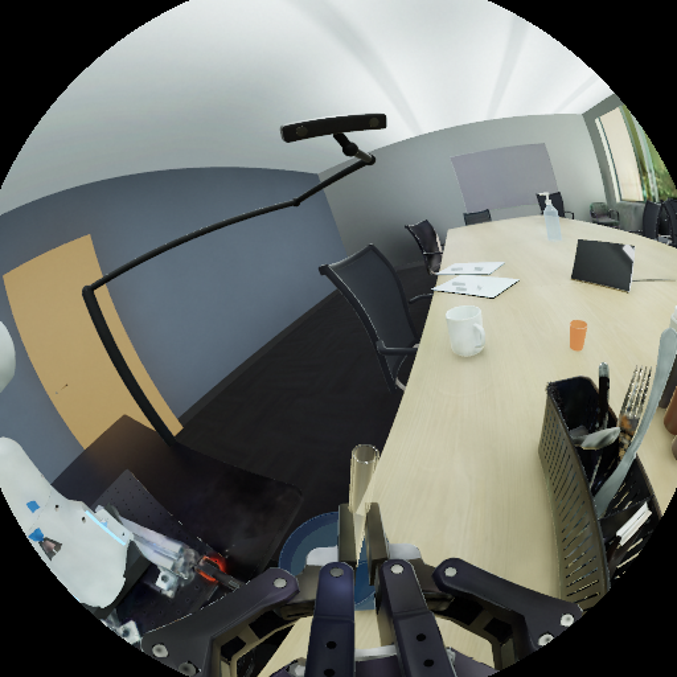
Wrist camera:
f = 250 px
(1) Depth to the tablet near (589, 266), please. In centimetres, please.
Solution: 53.3 cm
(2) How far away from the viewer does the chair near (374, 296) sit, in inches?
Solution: 39.6 in
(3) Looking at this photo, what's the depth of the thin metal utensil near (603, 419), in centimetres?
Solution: 11.9 cm
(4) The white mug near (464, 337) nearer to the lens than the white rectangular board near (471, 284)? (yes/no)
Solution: yes
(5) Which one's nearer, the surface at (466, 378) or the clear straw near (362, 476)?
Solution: the clear straw near (362, 476)
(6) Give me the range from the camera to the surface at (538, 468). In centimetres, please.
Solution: 22.0 cm
